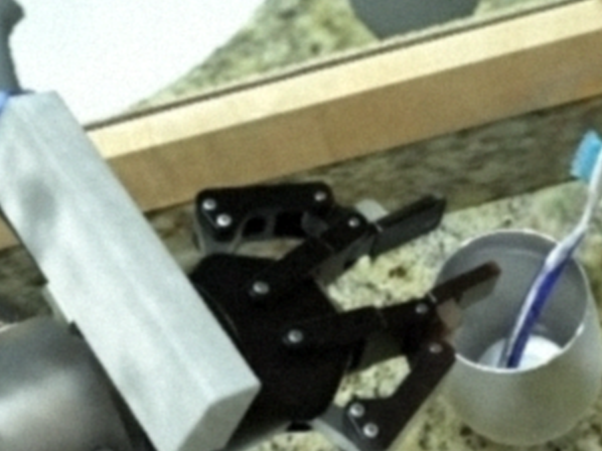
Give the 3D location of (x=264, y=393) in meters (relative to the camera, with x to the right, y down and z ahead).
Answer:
(-0.014, 0.064, 0.521)

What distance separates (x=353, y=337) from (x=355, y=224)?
0.056 metres

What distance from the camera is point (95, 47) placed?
66.7 cm

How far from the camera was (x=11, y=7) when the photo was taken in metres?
0.636

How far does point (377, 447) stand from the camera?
51.2 centimetres

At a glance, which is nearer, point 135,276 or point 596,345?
point 135,276

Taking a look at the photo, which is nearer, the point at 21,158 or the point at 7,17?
the point at 21,158

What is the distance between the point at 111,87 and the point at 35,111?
0.734 ft

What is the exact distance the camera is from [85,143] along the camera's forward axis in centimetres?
47.0

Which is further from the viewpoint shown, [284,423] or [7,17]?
[7,17]

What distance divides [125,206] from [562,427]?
0.320m

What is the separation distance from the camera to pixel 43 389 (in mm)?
471

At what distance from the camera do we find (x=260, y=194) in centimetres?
57.5

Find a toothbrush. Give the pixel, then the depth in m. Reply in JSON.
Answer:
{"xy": [600, 166], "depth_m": 0.605}

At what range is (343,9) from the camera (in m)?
0.672

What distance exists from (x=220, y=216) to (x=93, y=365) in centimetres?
9.8

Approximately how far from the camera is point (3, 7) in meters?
0.635

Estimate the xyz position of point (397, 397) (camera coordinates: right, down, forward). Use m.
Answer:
(0.037, 0.066, 0.526)
